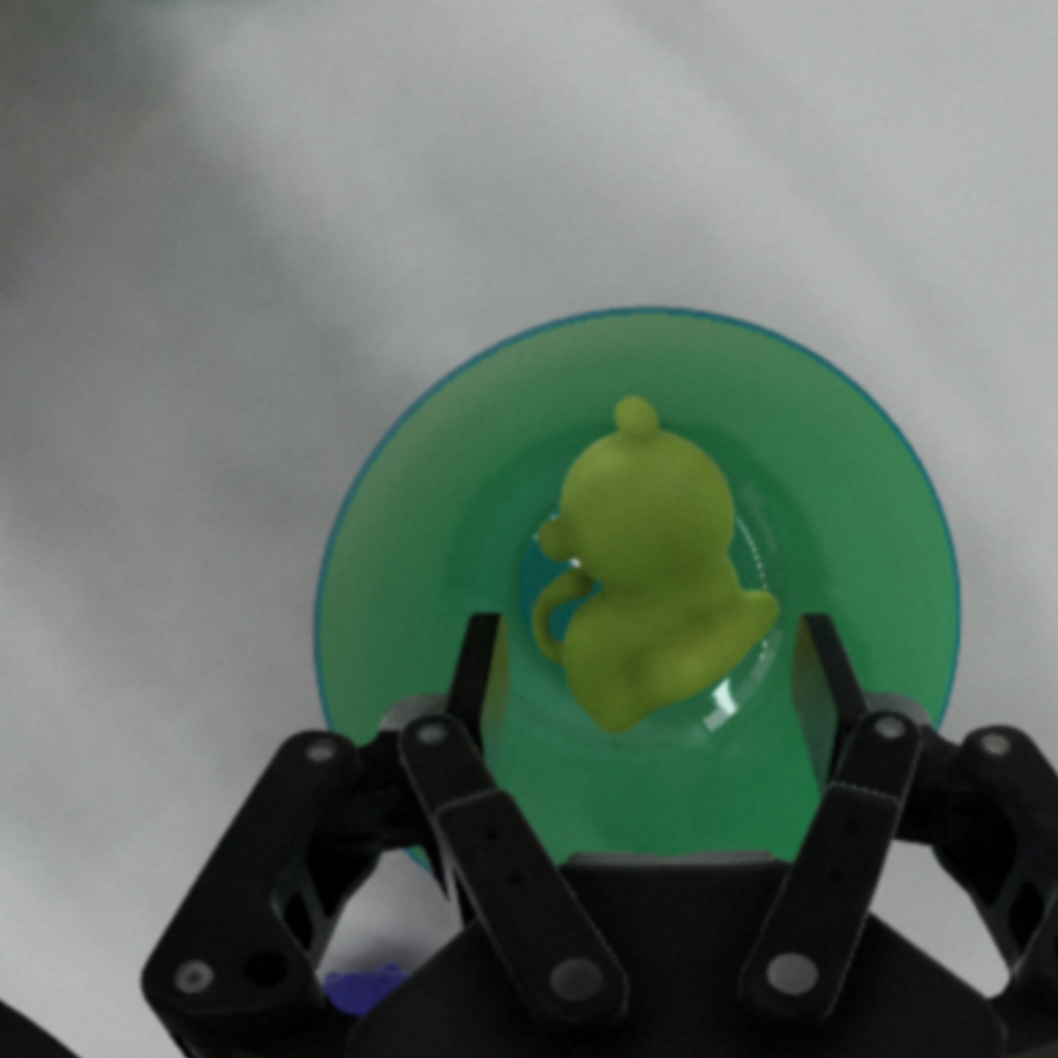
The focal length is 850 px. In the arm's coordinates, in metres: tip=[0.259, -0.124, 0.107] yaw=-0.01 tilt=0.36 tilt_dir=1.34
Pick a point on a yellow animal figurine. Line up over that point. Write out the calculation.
Yellow animal figurine: at (647, 628)
Going straight down, the gripper lands at: (626, 593)
Error right in the image ≈ 0.005 m
Error up in the image ≈ -0.010 m
Image right, in the arm's axes = (cos(yaw), sin(yaw)) = (cos(-0.01), sin(-0.01)) = (1.000, -0.010)
Image up, in the arm's axes = (-sin(yaw), cos(yaw)) = (0.010, 1.000)
Move = error right × image right + error up × image up = 0.005 × (1.000, -0.010) + (-0.010) × (0.010, 1.000) = (0.005, -0.010) m
Target = tip + move = (0.259, -0.124) + (0.005, -0.010) = (0.264, -0.134) m
Distance to move = √(0.005² + (-0.010)²) = 0.011 m
Lined up before moving (within 0.02 m)? 0.011 < 0.02, so yes
